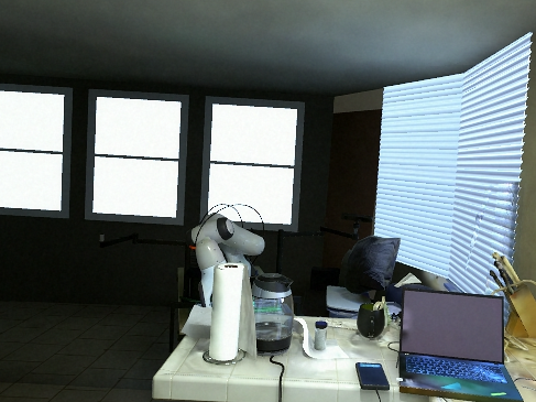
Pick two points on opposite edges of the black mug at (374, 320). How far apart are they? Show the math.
Real size ≈ 10.1 cm
Opposite edges: (356, 320), (385, 320)
Size in the image = 385 - 356 = 29 px
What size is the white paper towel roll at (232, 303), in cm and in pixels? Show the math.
Real size ≈ 28.7 cm
Opposite edges: (232, 263), (232, 359)
Size in the image = 359 - 263 = 96 px
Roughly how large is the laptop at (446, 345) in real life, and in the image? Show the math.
Real size ≈ 32.7 cm
Opposite edges: (399, 341), (504, 351)
Size in the image = √((504 - 399)² + (351 - 341)²) = 105 px
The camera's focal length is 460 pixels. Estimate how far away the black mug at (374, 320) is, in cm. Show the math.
Depth = focal length · real size / size in the image = 460 · 10.1 / 29 = 160.2 cm
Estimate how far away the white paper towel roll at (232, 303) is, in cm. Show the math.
Depth = focal length · real size / size in the image = 460 · 28.7 / 96 = 137.5 cm
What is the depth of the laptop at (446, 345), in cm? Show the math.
Depth = focal length · real size / size in the image = 460 · 32.7 / 105 = 143.3 cm
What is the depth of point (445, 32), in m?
2.203
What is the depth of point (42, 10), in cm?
224.2
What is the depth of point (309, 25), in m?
2.229
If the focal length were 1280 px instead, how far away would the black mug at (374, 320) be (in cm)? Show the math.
Depth = focal length · real size / size in the image = 1280 · 10.1 / 29 = 445.8 cm
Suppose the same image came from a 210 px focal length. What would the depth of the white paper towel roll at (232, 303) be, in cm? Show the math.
Depth = focal length · real size / size in the image = 210 · 28.7 / 96 = 62.8 cm
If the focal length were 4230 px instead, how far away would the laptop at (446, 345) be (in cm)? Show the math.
Depth = focal length · real size / size in the image = 4230 · 32.7 / 105 = 1317.3 cm
